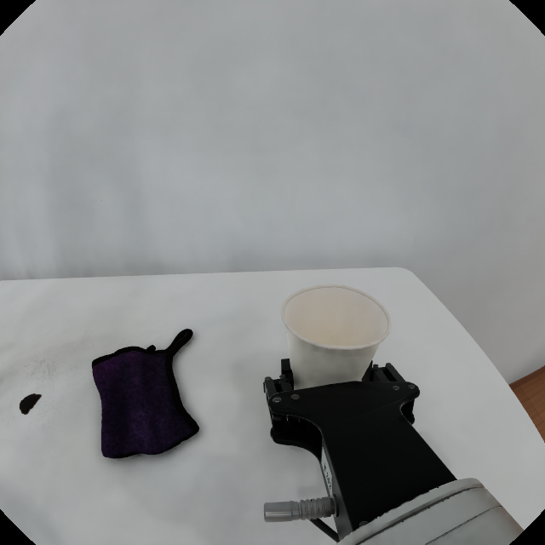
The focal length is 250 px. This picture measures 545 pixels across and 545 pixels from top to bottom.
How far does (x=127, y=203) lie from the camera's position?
38.7 centimetres

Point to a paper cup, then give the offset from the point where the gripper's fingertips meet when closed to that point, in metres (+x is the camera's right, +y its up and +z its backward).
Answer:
(333,318), offset (0.007, 0.041, -0.005)

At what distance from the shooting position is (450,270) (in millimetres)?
451

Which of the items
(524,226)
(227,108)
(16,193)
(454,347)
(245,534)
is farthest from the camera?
(524,226)

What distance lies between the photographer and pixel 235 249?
43.1 centimetres

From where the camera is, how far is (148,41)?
0.253m

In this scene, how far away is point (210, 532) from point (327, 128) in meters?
0.481

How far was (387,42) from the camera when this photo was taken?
25.7cm

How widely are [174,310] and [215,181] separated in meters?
0.211

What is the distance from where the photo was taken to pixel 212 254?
43.5 cm

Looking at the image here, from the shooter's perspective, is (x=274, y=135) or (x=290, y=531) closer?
(x=290, y=531)

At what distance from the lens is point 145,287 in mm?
392

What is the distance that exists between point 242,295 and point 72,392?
265 millimetres

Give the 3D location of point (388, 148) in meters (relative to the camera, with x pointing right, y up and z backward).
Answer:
(0.194, 0.207, -0.348)

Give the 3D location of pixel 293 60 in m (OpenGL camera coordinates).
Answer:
(0.032, 0.328, -0.286)

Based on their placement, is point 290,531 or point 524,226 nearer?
point 290,531

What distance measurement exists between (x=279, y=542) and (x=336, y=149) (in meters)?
0.461

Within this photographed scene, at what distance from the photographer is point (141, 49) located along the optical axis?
259 millimetres
